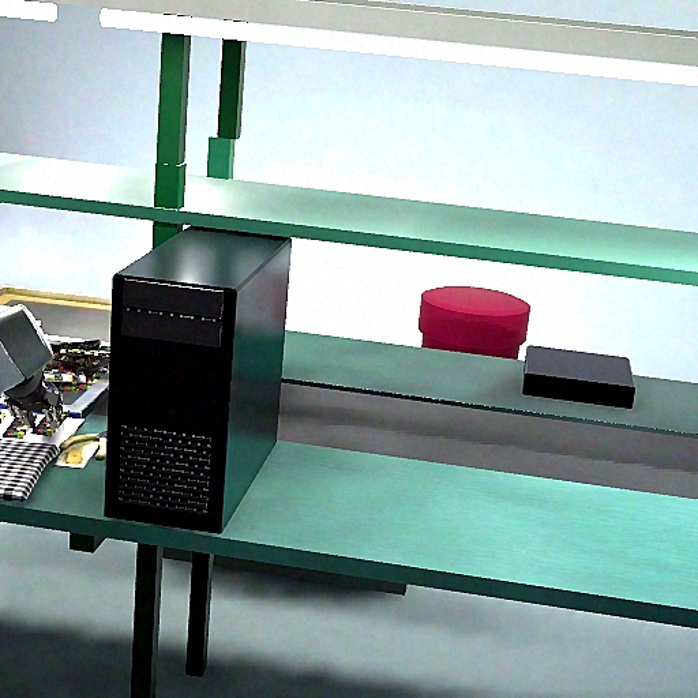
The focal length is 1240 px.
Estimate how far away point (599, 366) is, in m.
2.805
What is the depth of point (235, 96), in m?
2.525
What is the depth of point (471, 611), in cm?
333.3
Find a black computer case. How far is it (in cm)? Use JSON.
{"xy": [210, 284], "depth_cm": 181.4}
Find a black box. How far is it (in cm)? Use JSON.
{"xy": [556, 372], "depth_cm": 272.4}
